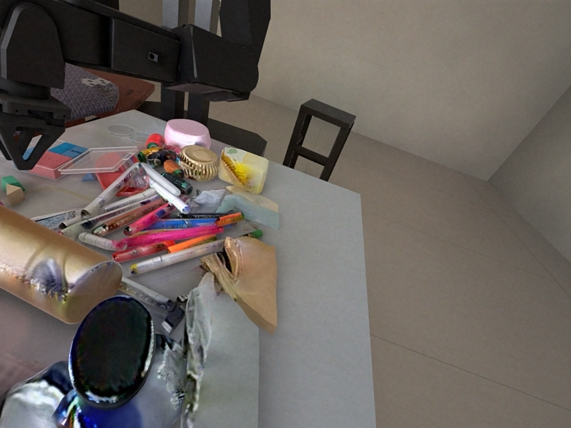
- Tell me how far into the scene the yellow container at x=234, y=167 sits, measured from the camera. Reply in plain English.
- The camera is 511 millimeters from the yellow container at x=234, y=167.
- Checking: how far is the surface at x=35, y=13 from my camera right now? Reply in plain English.
- Estimated at 270 millimeters.
- Find the distance between the surface at x=157, y=215 and the camera. Reply in plain English.
- Roughly 375 millimeters from the viewpoint.
- Check: the marker at x=175, y=190 nearer than 1000 millimeters to camera?
- yes
- Need depth of the clear plastic container at x=104, y=159 from the camera. Reply in plain English.
- Depth: 434 millimeters.
- I'd like to know the distance between the black stool at x=313, y=108 and the yellow container at x=234, y=167. Reply in plain English.
- They're about 697 millimeters apart.
